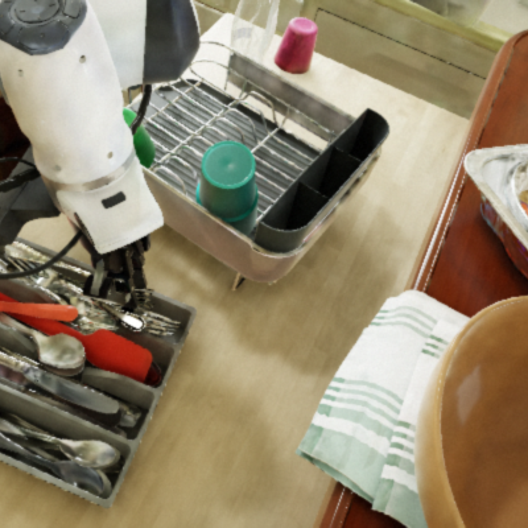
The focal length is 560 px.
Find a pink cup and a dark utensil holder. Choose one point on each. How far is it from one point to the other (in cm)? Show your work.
Pink cup: pixel (295, 53), depth ≈ 108.3 cm
Dark utensil holder: pixel (297, 218), depth ≈ 77.7 cm
Gap in the image plane ≈ 34.6 cm
Depth gap = 108.3 − 77.7 = 30.6 cm
Distance = √(gap in the image plane² + depth gap²) = √(34.6² + 30.6²) = 46.2 cm
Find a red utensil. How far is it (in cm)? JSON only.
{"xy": [132, 358], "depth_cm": 66.5}
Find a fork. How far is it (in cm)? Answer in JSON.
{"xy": [27, 251], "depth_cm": 70.2}
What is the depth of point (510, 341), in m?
0.513
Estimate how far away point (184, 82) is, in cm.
96.7
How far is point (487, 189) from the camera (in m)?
0.675
